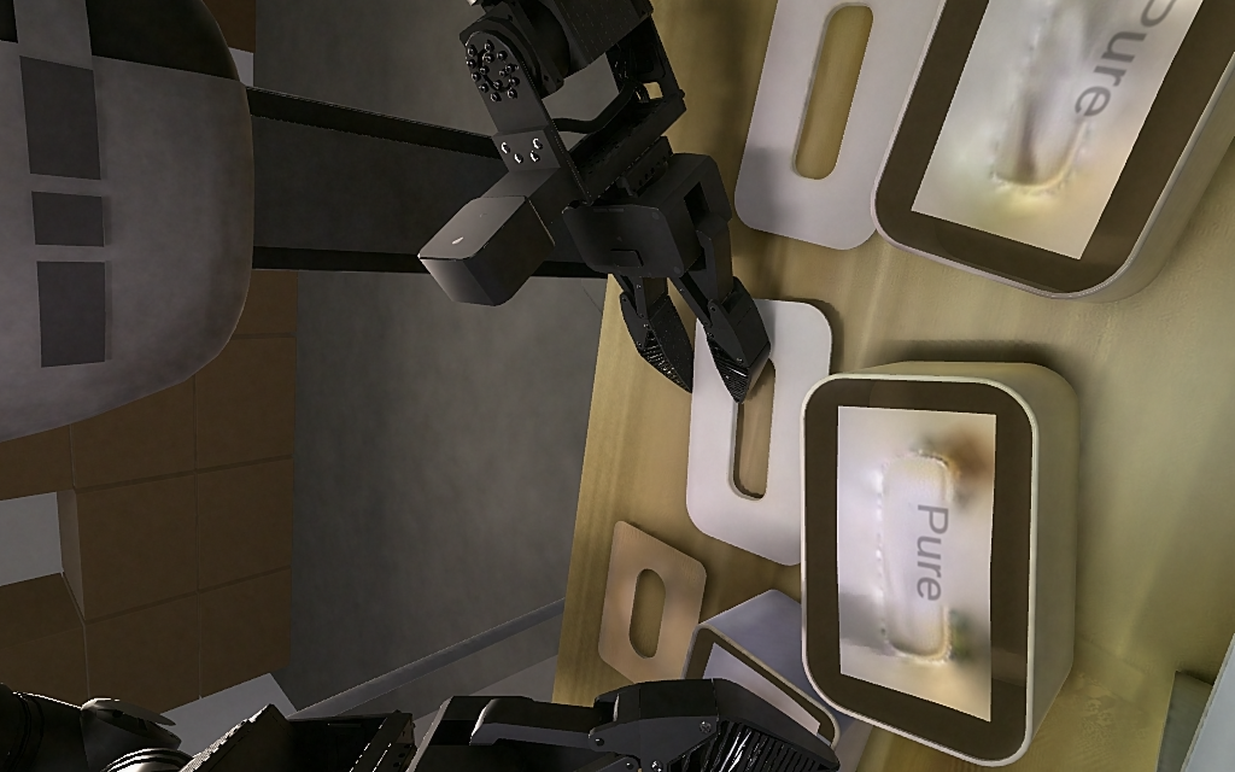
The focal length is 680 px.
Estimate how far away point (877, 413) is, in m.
0.338
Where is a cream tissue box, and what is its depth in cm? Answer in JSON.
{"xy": [913, 619], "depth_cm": 33.7}
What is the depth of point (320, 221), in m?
0.606
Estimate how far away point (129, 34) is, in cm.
30.4
